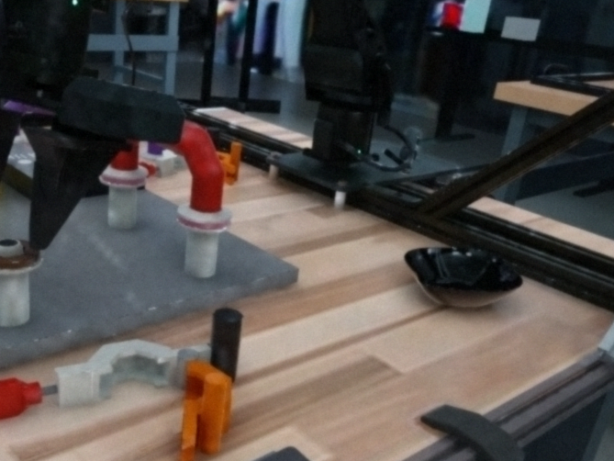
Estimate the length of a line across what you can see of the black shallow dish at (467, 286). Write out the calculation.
Physical size ≈ 9.0 cm
Edge pixels: (412, 274), (523, 281)
Size in pixels = √((523 − 412)² + (281 − 274)²) = 111 px
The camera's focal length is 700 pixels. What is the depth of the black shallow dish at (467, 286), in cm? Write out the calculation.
Distance from the camera = focal length × physical size / size in pixels = 700 × 9.0 / 111 = 56.8 cm
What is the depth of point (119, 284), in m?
0.495
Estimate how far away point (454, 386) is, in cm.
44.0
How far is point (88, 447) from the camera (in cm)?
35.4
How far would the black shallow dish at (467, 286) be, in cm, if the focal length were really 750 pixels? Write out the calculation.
Distance from the camera = focal length × physical size / size in pixels = 750 × 9.0 / 111 = 60.8 cm
